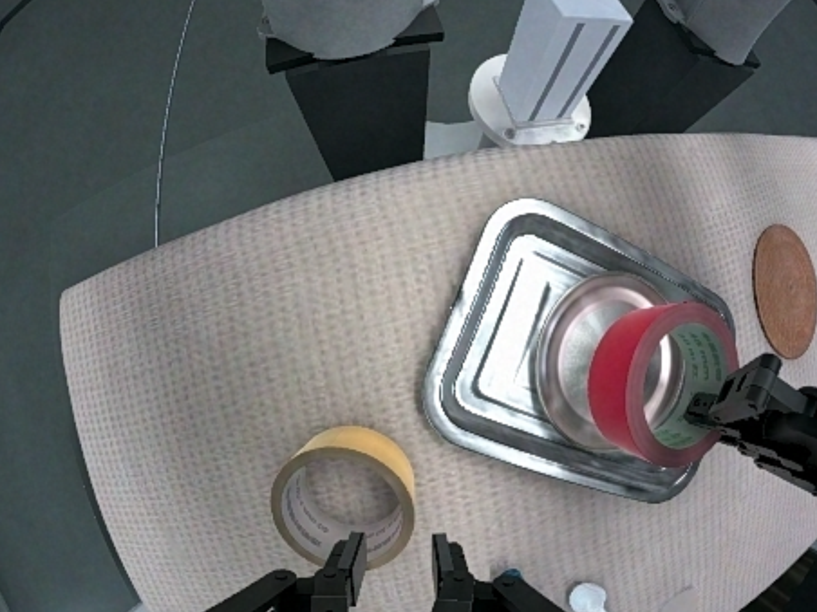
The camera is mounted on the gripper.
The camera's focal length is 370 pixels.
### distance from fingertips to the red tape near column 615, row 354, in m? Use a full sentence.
The Euclidean distance from the gripper fingertips to the red tape near column 615, row 354 is 0.161 metres.

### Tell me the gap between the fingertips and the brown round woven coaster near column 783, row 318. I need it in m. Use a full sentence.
The gap between the jaw tips and the brown round woven coaster is about 0.437 metres.

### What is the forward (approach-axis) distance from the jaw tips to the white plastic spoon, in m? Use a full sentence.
The forward offset of the white plastic spoon from the gripper's fingertips along the gripper's axis is 0.104 metres.

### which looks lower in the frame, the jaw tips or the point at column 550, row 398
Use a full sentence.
The jaw tips are lower in the frame.

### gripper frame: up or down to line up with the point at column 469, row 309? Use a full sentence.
To aim directly at the point at column 469, row 309, the end effector must shift, in its own frame, up.

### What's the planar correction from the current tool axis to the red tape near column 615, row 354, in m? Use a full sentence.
Aligning the claw with the red tape near column 615, row 354 in the gripper's own frame takes 0.125 metres to the right and 0.096 metres up.

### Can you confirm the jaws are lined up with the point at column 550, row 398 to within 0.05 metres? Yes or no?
No

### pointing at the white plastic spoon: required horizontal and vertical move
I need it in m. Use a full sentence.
Centering the claw on the white plastic spoon means moving it 0.166 metres to the right and 0.133 metres down.

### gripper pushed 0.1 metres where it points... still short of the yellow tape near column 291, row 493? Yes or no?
No

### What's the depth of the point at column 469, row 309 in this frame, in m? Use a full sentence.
The point at column 469, row 309 sits 0.251 metres from the camera.

